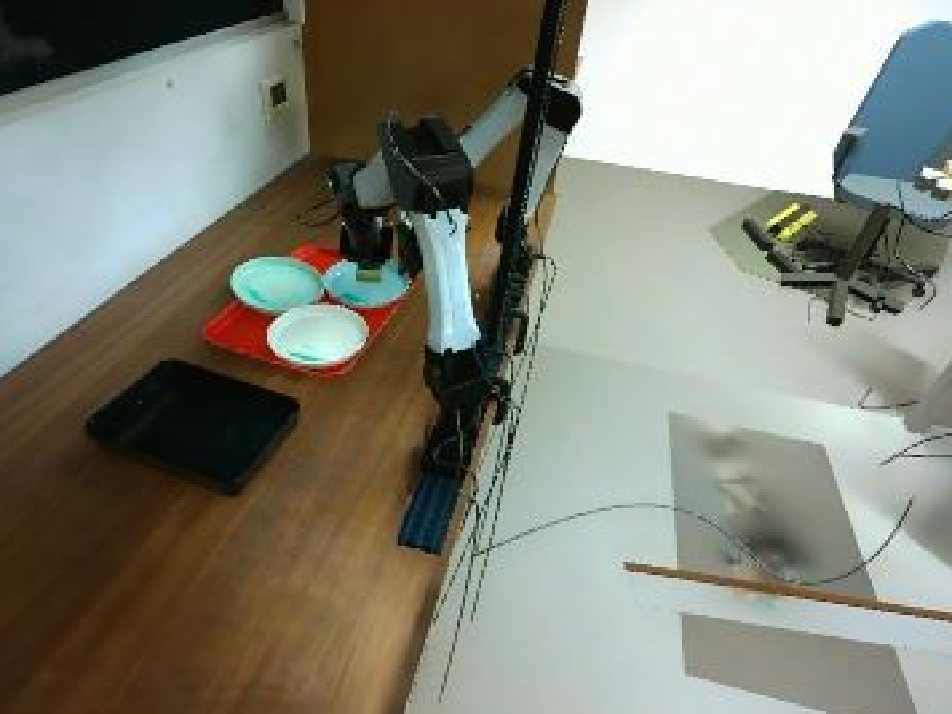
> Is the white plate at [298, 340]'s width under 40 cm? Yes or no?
yes
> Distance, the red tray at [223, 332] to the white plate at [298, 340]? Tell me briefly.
About 14.6 cm apart.
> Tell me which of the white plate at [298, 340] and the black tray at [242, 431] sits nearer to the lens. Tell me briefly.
the black tray
